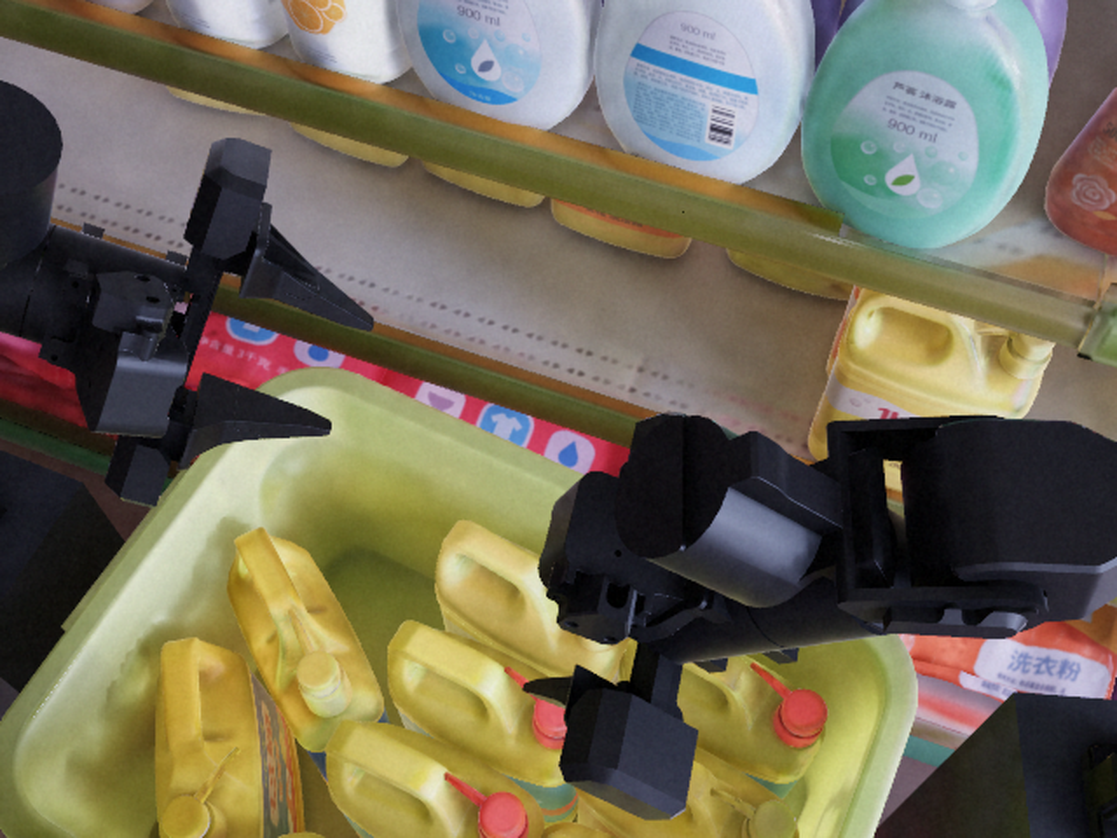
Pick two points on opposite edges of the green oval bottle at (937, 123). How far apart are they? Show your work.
Real size ≈ 14.3 cm
Edge pixels: (801, 123), (1043, 123)
Size in pixels = 1043 - 801 = 242 px
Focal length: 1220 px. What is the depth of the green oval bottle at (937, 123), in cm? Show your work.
Depth = focal length * real size / size in pixels = 1220 * 14.3 / 242 = 72.1 cm
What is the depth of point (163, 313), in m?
0.527
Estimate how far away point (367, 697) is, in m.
0.850
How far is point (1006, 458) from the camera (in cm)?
44.3
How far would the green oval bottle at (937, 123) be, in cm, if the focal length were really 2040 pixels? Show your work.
Depth = focal length * real size / size in pixels = 2040 * 14.3 / 242 = 120.5 cm
